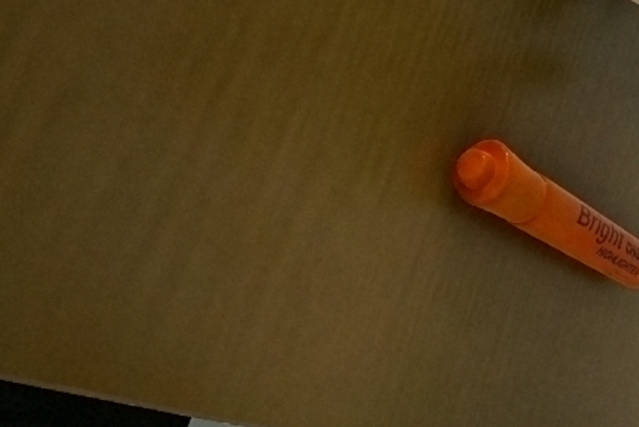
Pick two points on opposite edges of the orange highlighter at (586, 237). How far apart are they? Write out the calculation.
Actual span ≈ 1.7 cm
Edge pixels: (575, 258), (601, 214)
Span in the image = √((601 − 575)² + (258 − 214)²) = 51 px
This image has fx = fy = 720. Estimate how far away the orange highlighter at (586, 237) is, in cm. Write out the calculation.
Depth = focal length × actual span / span in the image = 720 × 1.7 / 51 = 24.0 cm
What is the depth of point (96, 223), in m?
0.136
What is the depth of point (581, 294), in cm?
27.7
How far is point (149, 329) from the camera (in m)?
0.147
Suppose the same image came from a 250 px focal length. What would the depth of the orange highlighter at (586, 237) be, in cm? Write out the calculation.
Depth = focal length × actual span / span in the image = 250 × 1.7 / 51 = 8.3 cm
